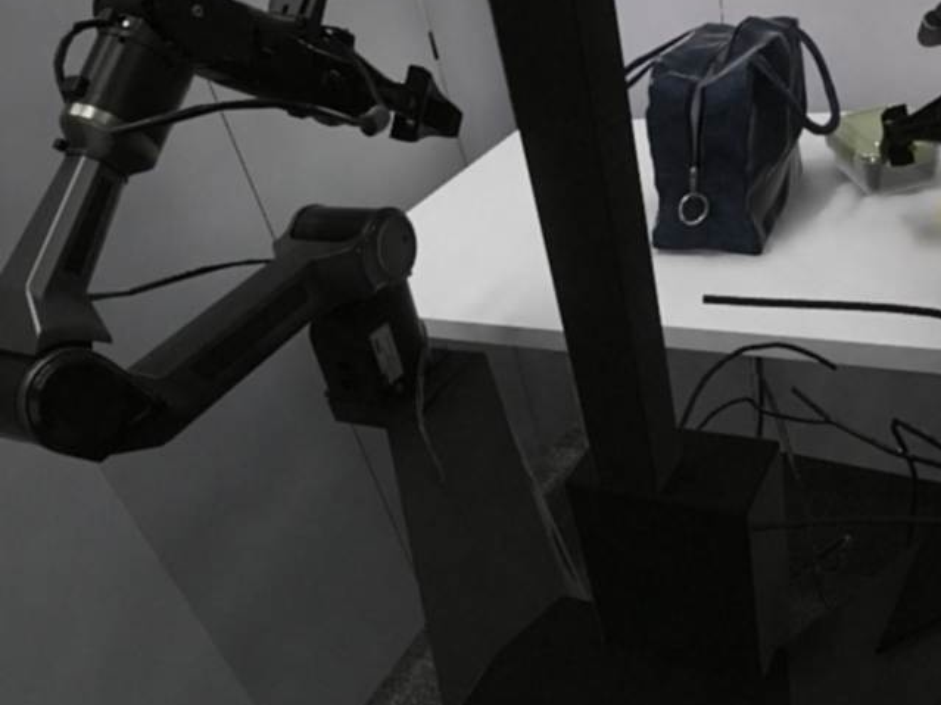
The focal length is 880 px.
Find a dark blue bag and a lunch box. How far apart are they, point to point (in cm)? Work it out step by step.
Dark blue bag: at (754, 91), depth ≈ 88.1 cm
Lunch box: at (882, 181), depth ≈ 96.6 cm
Difference across the image ≈ 17.1 cm
Depth difference = 96.6 - 88.1 = 8.5 cm
Total distance = sqrt(difference across the image^2 + depth difference^2) = sqrt(17.1^2 + 8.5^2) = 19.1 cm
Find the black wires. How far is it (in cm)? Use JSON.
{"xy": [709, 299], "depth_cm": 46.2}
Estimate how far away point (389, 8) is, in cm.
123.7
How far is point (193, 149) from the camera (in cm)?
98.6
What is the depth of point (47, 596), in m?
0.961
